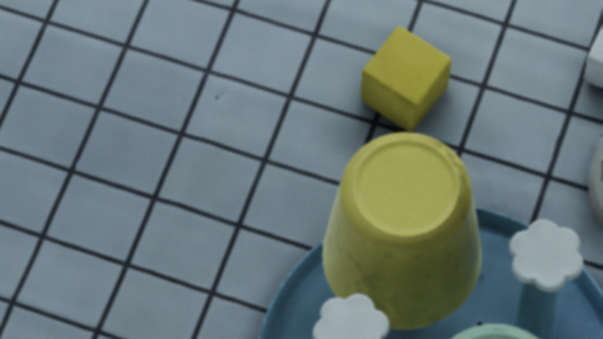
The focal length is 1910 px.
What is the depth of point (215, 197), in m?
0.990
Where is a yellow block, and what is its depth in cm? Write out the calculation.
Pixel: (420, 74)
Opposite edges: (381, 113), (428, 43)
Apparent size = sqrt((428 - 381)^2 + (113 - 43)^2) = 84 px
Actual size ≈ 4.5 cm
Depth = focal length * actual size / apparent size = 1910 * 4.5 / 84 = 102.3 cm
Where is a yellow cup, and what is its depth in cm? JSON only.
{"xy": [423, 194], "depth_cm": 83.6}
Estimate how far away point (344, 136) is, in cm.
99.9
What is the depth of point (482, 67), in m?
1.009
